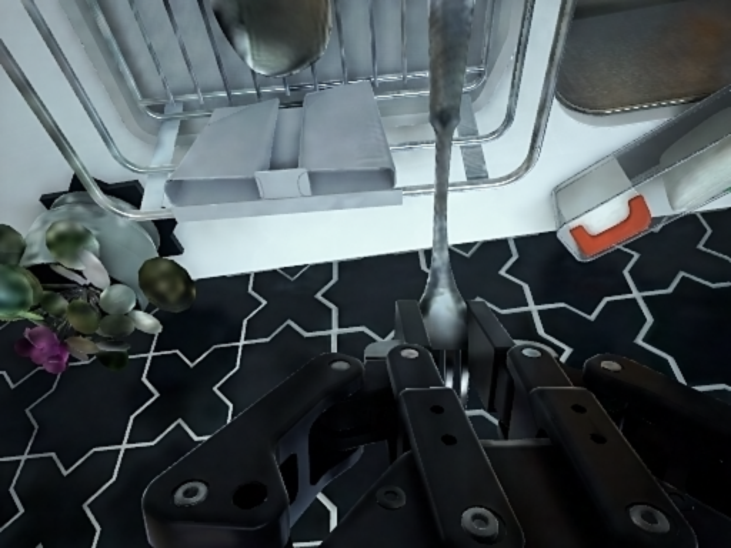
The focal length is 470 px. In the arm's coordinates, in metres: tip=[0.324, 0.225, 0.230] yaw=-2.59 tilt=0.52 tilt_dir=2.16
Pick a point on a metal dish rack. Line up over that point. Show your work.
Metal dish rack: pixel (7, 63)
Where the gripper would land: (385, 2)
Offset right in the image ≈ -0.218 m
Offset up in the image ≈ 0.011 m, ignoring height (the point only appears below the landing spot because of the viewpoint)
Image right, in the arm's axes = (cos(yaw), sin(yaw)) = (cos(-2.59), sin(-2.59)) = (-0.852, -0.524)
Image up, in the arm's axes = (-sin(yaw), cos(yaw)) = (0.524, -0.852)
Move = offset right × image right + offset up × image up = -0.218 × (-0.852, -0.524) + 0.011 × (0.524, -0.852) = (0.191, 0.105) m
New position = tip + move = (0.324, 0.225) + (0.191, 0.105) = (0.515, 0.330) m
Distance to move = √(0.191² + 0.105²) = 0.218 m
Already lined up (within 0.02 m)? 0.218 ≥ 0.02, so no
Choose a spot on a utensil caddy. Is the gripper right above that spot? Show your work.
Utensil caddy: pixel (273, 164)
Where the gripper would land: (385, 2)
Offset right in the image ≈ -0.085 m
Offset up in the image ≈ -0.079 m
Image right, in the arm's axes = (cos(yaw), sin(yaw)) = (cos(-2.59), sin(-2.59)) = (-0.852, -0.524)
Image up, in the arm's axes = (-sin(yaw), cos(yaw)) = (0.524, -0.852)
Move = offset right × image right + offset up × image up = -0.085 × (-0.852, -0.524) + (-0.079) × (0.524, -0.852) = (0.031, 0.112) m
New position = tip + move = (0.324, 0.225) + (0.031, 0.112) = (0.355, 0.337) m
Distance to move = √(0.031² + 0.112²) = 0.116 m
Lined up (within 0.02 m)? 0.116 ≥ 0.02, so no
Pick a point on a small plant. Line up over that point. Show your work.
Small plant: pixel (107, 281)
Where the gripper would land: (385, 2)
Offset right in the image ≈ -0.239 m
Offset up in the image ≈ -0.186 m
Image right, in the arm's axes = (cos(yaw), sin(yaw)) = (cos(-2.59), sin(-2.59)) = (-0.852, -0.524)
Image up, in the arm's axes = (-sin(yaw), cos(yaw)) = (0.524, -0.852)
Move = offset right × image right + offset up × image up = -0.239 × (-0.852, -0.524) + (-0.186) × (0.524, -0.852) = (0.106, 0.284) m
New position = tip + move = (0.324, 0.225) + (0.106, 0.284) = (0.430, 0.509) m
Distance to move = √(0.106² + 0.284²) = 0.303 m
Already lined up (within 0.02 m)? 0.303 ≥ 0.02, so no
